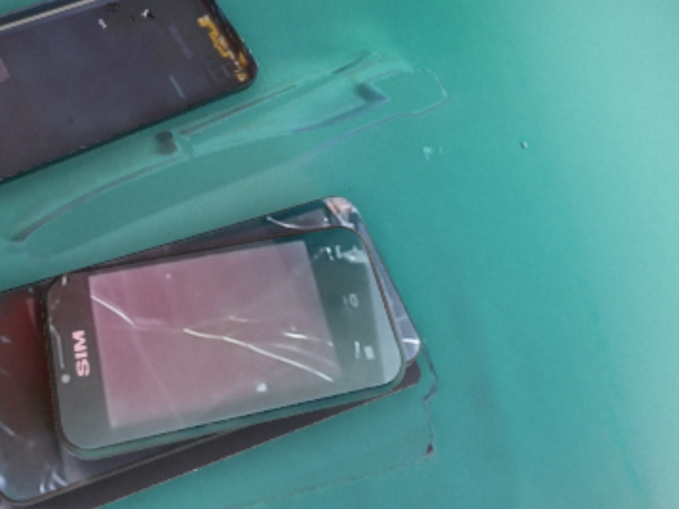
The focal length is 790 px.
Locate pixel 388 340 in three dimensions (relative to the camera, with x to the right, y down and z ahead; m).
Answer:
(0.017, 0.030, 0.278)

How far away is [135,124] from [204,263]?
0.083 meters

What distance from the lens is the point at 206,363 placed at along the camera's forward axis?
10.28 inches

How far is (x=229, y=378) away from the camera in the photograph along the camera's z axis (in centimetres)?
26.0

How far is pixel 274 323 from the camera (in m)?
0.272

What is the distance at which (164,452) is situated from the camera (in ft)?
0.851

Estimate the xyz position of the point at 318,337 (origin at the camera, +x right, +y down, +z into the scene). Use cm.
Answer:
(-0.7, 2.8, 27.3)

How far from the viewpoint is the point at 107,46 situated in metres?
0.336

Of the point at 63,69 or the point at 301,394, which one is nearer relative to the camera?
the point at 301,394

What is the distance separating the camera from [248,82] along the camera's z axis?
33.3 centimetres

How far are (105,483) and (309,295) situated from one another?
9.2 cm

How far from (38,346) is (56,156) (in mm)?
84

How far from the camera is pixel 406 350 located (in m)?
0.291

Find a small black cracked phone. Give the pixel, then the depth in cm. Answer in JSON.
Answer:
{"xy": [333, 320], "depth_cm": 27.7}

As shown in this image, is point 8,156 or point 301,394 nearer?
point 301,394

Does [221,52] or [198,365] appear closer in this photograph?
[198,365]

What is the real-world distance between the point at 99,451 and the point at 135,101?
0.497 ft

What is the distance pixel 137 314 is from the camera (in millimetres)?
263
